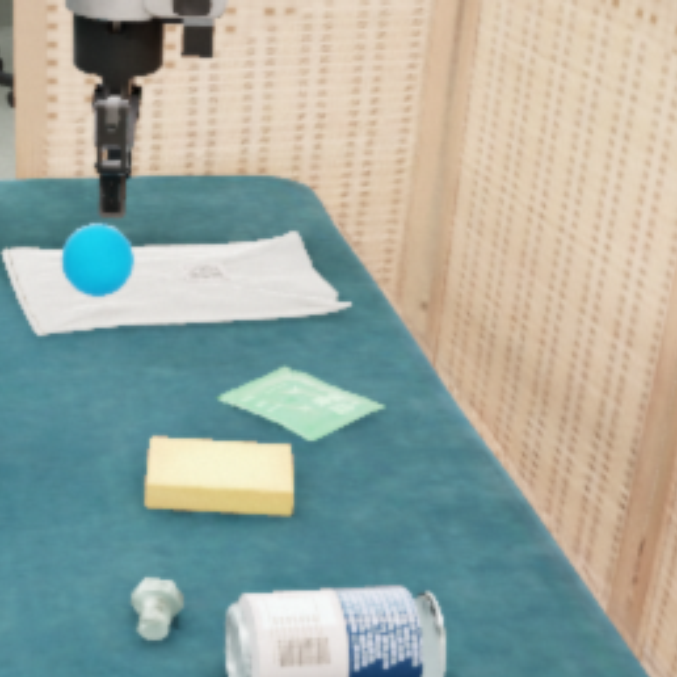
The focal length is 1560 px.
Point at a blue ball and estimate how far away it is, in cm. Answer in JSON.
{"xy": [93, 263], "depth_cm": 133.3}
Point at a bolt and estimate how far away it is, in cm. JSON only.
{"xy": [153, 599], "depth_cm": 92.4}
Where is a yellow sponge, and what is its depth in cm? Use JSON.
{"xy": [192, 468], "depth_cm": 106.8}
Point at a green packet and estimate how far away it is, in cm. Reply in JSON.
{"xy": [318, 410], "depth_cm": 118.7}
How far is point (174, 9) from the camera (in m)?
1.23
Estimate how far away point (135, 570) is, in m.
0.99
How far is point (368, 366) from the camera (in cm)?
126.8
